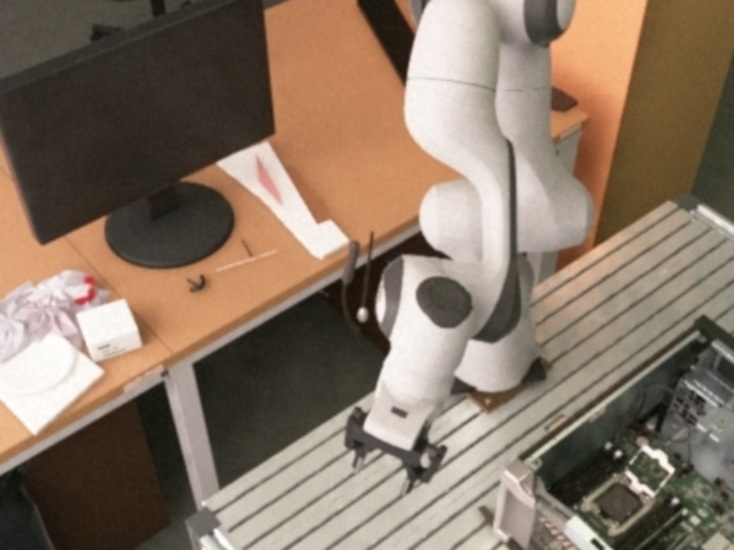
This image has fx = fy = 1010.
**Question:** Distance of the crumpled wrap located at (42, 322) from camera < 2.5 m? True or false?
**Answer:** True.

**Question:** From this vantage point, how far off is the point at (297, 207) (m)?
**Answer:** 2.15 m.

**Question:** How far away does the open computer case located at (591, 511) sit from the point where this was shot (m)?
**Answer:** 1.51 m.

**Question:** What distance is the flat white square located at (25, 378) from the camera at (m)?
**Answer:** 1.82 m.

**Question:** I need to know which of the point at (461, 3) and the point at (584, 177) is farther from the camera.
**Answer:** The point at (584, 177).

**Question:** Can you measure the small white box located at (113, 330) to the flat white square located at (25, 378) (m)?
**Answer:** 0.17 m.

**Question:** Give the 3D distance separating the crumpled wrap located at (42, 322) and the open computer case located at (591, 511). Give it in m.
**Answer:** 1.04 m.

